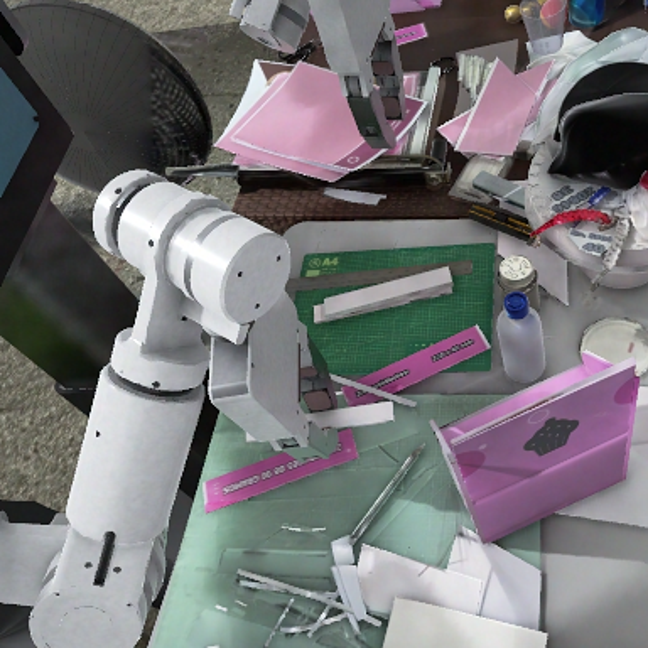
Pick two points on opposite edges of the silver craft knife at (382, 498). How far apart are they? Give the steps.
Real span ≈ 15.3 cm
Opposite edges: (349, 543), (423, 443)
Apparent span = √((423 − 349)² + (543 − 443)²) = 124 px
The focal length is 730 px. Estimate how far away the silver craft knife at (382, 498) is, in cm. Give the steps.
Distance from the camera = focal length × real span / apparent span = 730 × 15.3 / 124 = 90.1 cm
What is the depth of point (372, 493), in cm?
91.7
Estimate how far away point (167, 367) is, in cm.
49.9
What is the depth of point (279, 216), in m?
1.277
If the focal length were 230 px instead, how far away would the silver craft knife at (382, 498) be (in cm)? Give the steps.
Distance from the camera = focal length × real span / apparent span = 230 × 15.3 / 124 = 28.4 cm
